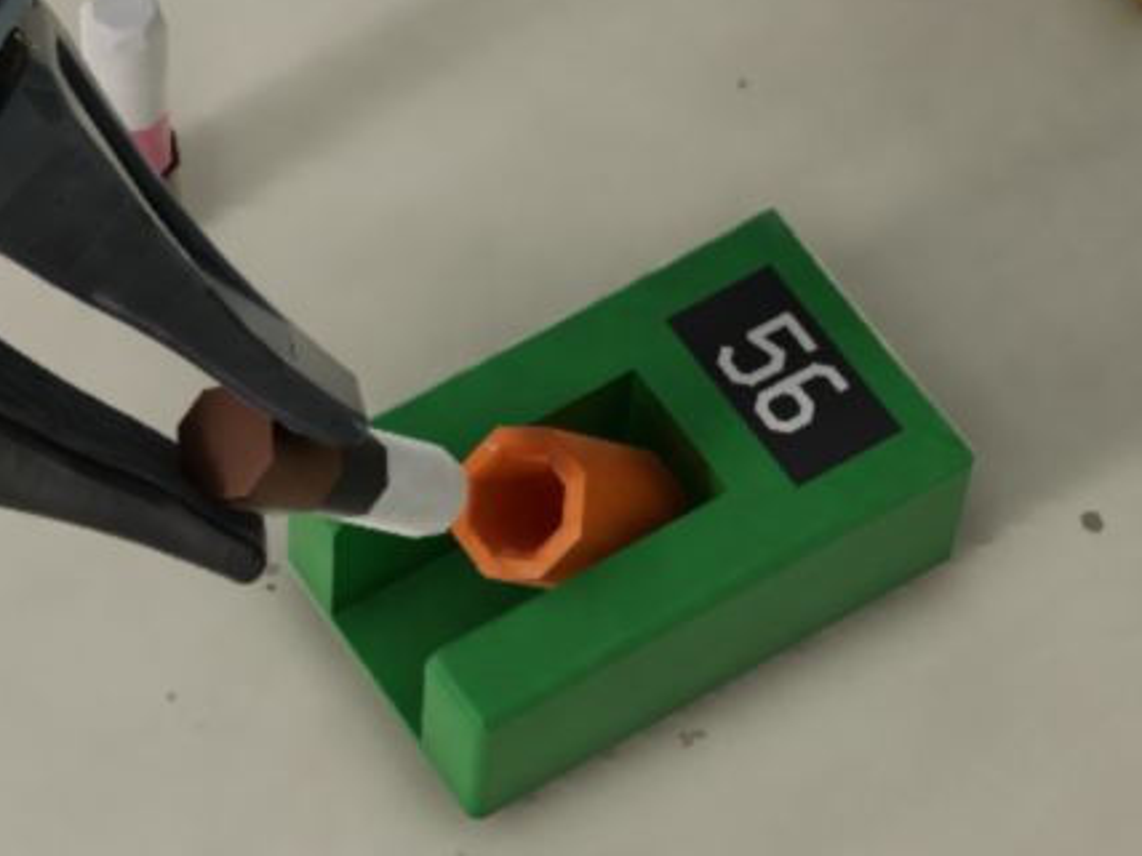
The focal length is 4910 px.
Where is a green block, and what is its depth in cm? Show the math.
Position in the image: (593, 612)
Edge pixels: (354, 658), (896, 356)
Apparent span = √((896 − 354)² + (658 − 356)²) = 620 px
Real span ≈ 9.6 cm
Depth = focal length × real span ÷ apparent span = 4910 × 9.6 ÷ 620 = 76.0 cm
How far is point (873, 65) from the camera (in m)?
0.83
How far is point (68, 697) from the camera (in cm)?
76.5
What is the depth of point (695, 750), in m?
0.76
